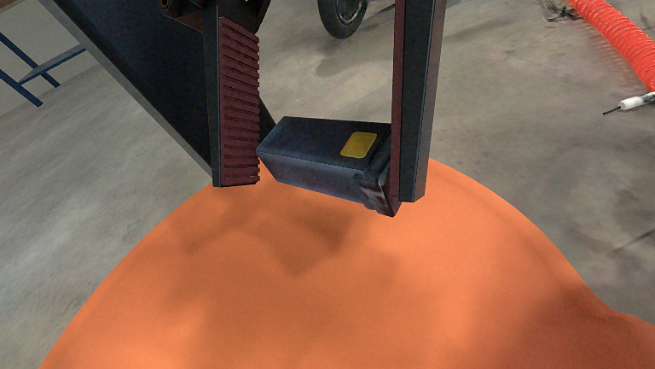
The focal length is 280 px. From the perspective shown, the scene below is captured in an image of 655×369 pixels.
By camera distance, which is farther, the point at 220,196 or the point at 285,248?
the point at 220,196

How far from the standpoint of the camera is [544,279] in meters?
0.12

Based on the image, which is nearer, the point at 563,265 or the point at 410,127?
the point at 410,127

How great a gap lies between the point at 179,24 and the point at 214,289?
0.40m

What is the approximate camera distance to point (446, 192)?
0.519 feet

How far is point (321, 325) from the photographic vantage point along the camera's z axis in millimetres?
125

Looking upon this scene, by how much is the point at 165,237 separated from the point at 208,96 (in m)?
0.14

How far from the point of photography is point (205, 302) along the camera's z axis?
15.3 cm

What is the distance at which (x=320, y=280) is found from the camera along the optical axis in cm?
13.9

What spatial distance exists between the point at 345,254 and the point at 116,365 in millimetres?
135

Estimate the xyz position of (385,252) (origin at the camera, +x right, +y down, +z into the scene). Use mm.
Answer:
(28, 34, 139)

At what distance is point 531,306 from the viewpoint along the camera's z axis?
11.0 cm

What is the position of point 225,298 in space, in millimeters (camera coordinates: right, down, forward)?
(-55, 61, 150)

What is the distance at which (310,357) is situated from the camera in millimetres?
118

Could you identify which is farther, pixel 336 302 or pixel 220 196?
pixel 220 196

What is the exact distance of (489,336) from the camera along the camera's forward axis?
0.10 metres

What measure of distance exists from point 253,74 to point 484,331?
0.14 m

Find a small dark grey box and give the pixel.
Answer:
[352,172]
